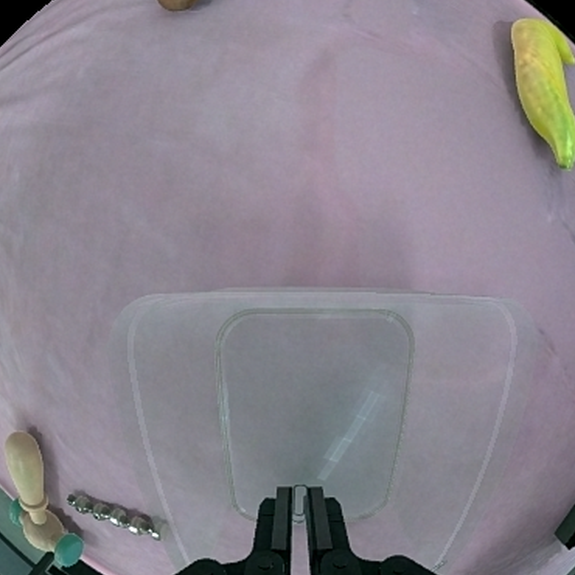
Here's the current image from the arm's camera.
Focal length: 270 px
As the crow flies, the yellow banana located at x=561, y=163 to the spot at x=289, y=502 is 8.7 in.
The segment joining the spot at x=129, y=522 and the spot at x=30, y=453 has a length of 3.3 in.
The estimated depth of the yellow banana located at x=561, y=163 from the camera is 3.5 in.
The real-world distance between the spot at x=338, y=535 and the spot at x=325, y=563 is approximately 0.7 in.
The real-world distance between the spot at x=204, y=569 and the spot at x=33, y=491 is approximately 6.8 in.
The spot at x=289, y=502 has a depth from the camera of 3.3 in.
